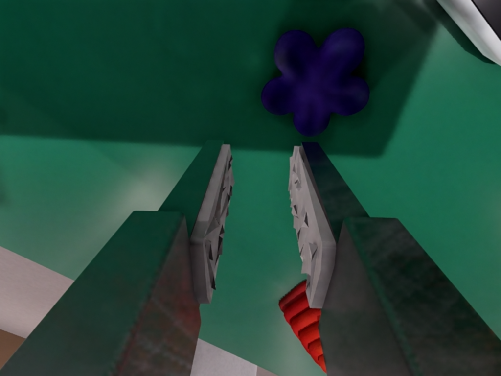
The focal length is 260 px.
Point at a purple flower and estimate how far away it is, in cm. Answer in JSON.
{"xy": [325, 92], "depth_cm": 7.8}
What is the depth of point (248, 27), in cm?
7.6
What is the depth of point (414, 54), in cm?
7.5
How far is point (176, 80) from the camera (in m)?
0.088
